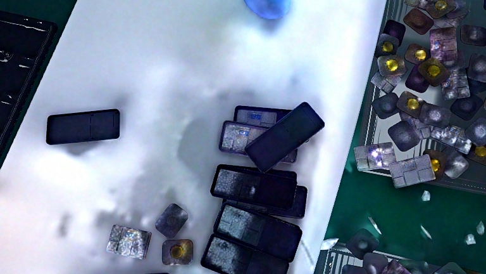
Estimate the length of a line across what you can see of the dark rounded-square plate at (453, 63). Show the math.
Physical span: about 3.6 cm
Edge pixels: (446, 69), (463, 56)
Span in the image = sqrt((463 - 446)^2 + (69 - 56)^2) = 21 px
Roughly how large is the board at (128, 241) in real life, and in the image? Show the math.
Physical span: about 6.4 cm
Edge pixels: (109, 237), (148, 246)
Span in the image = sqrt((148 - 109)^2 + (246 - 237)^2) = 40 px
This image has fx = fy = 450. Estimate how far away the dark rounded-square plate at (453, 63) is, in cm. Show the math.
Distance = focal length * physical span / span in the image = 450 * 3.6 / 21 = 77.1 cm
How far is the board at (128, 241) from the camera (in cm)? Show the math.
Distance = focal length * physical span / span in the image = 450 * 6.4 / 40 = 72.0 cm
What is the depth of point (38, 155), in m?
0.762
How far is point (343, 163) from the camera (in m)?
0.708
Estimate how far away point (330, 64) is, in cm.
76.1
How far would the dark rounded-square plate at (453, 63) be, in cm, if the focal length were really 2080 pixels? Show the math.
Distance = focal length * physical span / span in the image = 2080 * 3.6 / 21 = 356.6 cm
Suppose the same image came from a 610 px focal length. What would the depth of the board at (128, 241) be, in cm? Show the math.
Distance = focal length * physical span / span in the image = 610 * 6.4 / 40 = 97.6 cm
